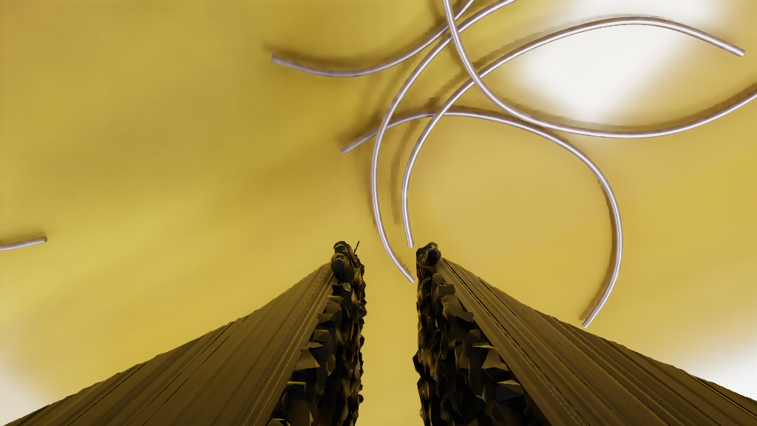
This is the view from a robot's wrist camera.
* **lateral correction for the spot at x=602, y=134:** Right.
* **the thin curved wire at x=654, y=134 offset above or below gripper aim (wrist camera):** Up by 1.4 cm.
* **fingertip plane to the thin curved wire at x=654, y=134:** 3.5 cm.
* **the spot at x=406, y=306 offset above or below gripper aim (wrist camera):** Down by 3.3 cm.
* **the thin curved wire at x=654, y=134 lateral displacement relative to the gripper:** Right by 5.5 cm.
* **the spot at x=602, y=134 vertical offset from gripper line, end-effector frame:** Up by 1.5 cm.
* **the spot at x=568, y=111 lateral side vs the fingertips:** Right.
